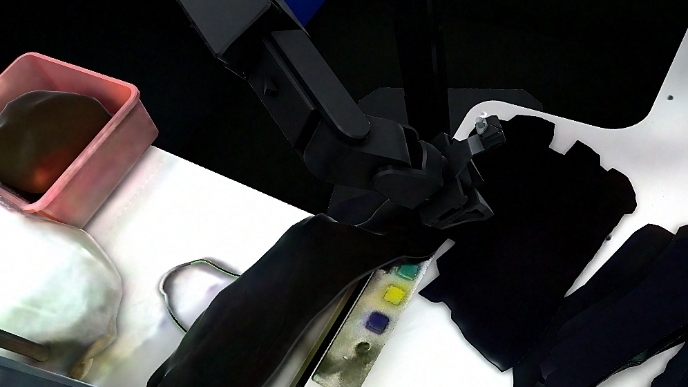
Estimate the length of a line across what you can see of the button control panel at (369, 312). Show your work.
Actual size ≈ 7.1 cm
Edges: (355, 304), (394, 326)
Size in pixels = √((394 − 355)² + (326 − 304)²) = 45 px
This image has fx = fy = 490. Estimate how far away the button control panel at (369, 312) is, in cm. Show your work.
Distance from the camera = focal length × actual size / size in pixels = 490 × 7.1 / 45 = 77.3 cm
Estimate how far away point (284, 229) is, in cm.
84.3
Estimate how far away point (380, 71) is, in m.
2.098
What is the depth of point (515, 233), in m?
0.725
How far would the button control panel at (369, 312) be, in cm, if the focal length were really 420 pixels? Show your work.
Distance from the camera = focal length × actual size / size in pixels = 420 × 7.1 / 45 = 66.3 cm
